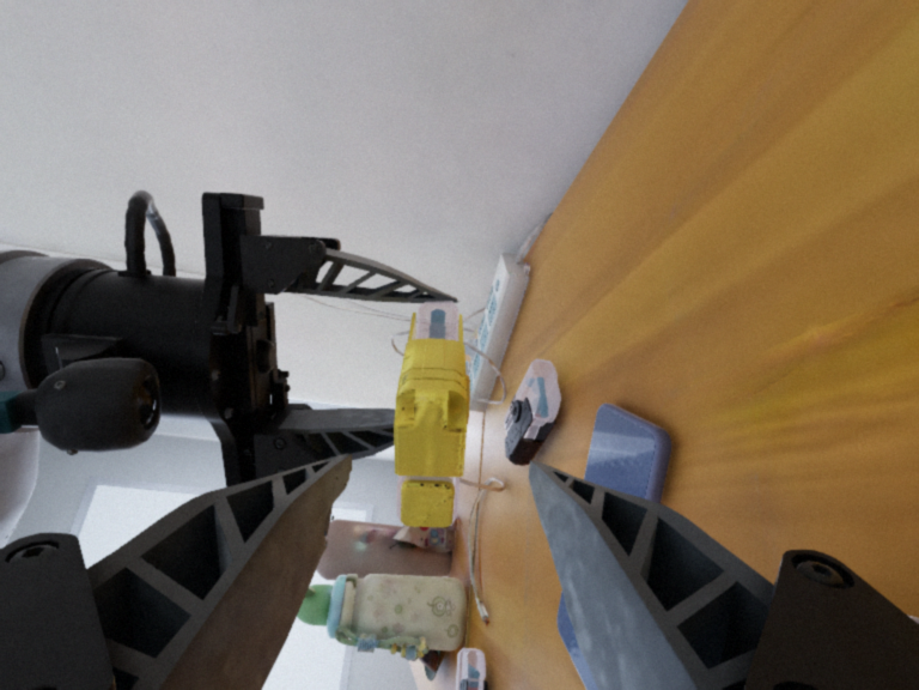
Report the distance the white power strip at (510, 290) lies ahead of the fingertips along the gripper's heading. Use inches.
17.0 in
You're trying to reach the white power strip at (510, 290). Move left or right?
Right
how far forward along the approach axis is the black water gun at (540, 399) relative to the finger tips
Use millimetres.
242 mm
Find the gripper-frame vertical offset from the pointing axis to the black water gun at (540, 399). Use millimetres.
68 mm down
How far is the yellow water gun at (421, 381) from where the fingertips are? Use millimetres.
35 mm
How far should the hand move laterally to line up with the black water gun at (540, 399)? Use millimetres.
74 mm right
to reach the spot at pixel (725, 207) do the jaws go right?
Yes
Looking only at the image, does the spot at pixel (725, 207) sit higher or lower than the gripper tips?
Higher
